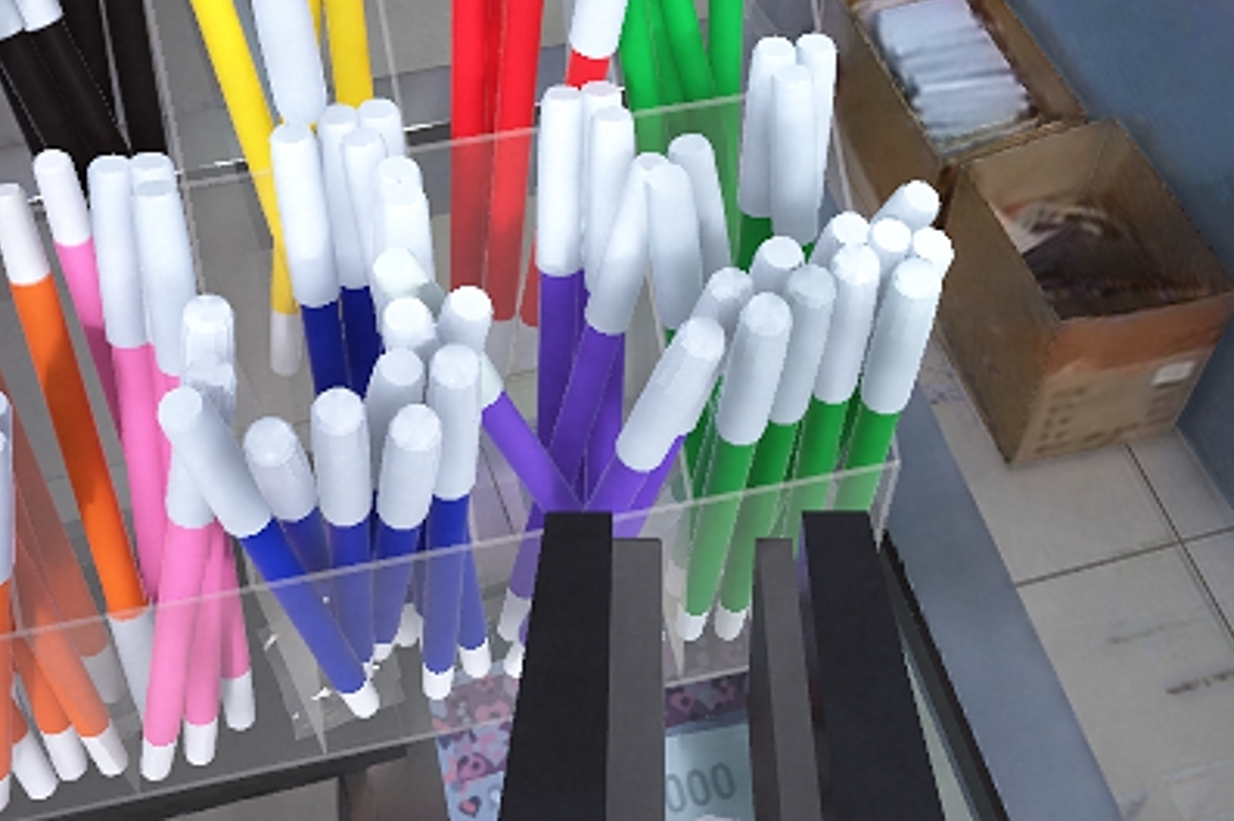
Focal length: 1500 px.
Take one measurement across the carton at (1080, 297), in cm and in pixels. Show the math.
Actual size ≈ 37.0 cm
Endpoints: (999, 152), (1158, 438)
Apparent size = √((1158 − 999)² + (438 − 152)²) = 327 px
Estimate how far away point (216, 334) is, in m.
0.260
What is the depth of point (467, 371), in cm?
25.0
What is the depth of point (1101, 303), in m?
1.765
